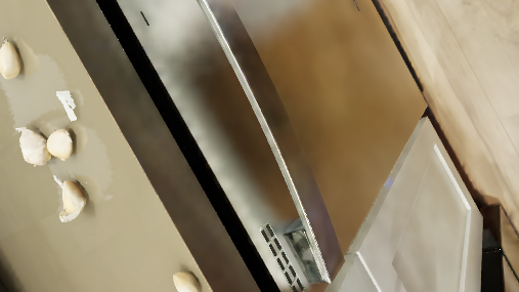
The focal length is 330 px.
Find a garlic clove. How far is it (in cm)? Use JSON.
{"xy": [7, 68], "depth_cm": 26.8}
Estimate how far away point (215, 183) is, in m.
0.287
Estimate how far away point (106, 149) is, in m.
0.246
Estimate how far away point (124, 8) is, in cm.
28.0
